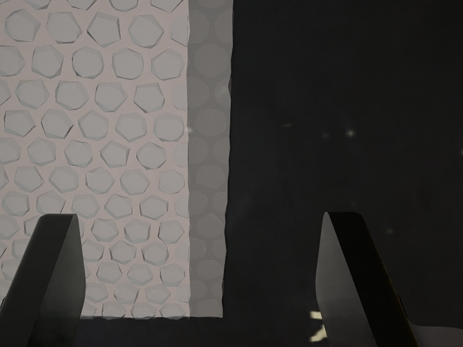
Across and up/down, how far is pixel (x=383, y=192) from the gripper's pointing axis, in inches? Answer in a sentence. To line the gripper up with pixel (x=383, y=192) in its own frame, it should move 2.5 inches to the right and 1.2 inches down.
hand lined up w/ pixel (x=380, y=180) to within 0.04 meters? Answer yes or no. no
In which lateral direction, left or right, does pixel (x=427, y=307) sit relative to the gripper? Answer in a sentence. For alignment with pixel (x=427, y=307), the direction of travel is right.
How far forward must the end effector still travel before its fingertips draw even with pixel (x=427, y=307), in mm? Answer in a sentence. Only counting the approach direction, pixel (x=427, y=307) is forward of the fingertip plane by 66 millimeters.
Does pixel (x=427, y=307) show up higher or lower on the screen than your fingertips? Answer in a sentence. Pixel (x=427, y=307) is lower in the image.
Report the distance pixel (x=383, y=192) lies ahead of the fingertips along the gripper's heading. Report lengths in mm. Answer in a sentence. Measured along the approach axis, the fingertips are short of pixel (x=383, y=192) by 65 millimeters.
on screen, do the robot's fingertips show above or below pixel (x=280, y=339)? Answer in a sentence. In the photo, the robot's fingertips are above pixel (x=280, y=339).
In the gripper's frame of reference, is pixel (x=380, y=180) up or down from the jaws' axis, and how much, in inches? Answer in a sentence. The up/down offset of pixel (x=380, y=180) from the tool axis, in the gripper frame, is 1.0 inches down.
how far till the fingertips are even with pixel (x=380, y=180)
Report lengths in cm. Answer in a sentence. Moving straight along its axis, the tool tip reaches the level of pixel (x=380, y=180) after 6.5 centimeters.
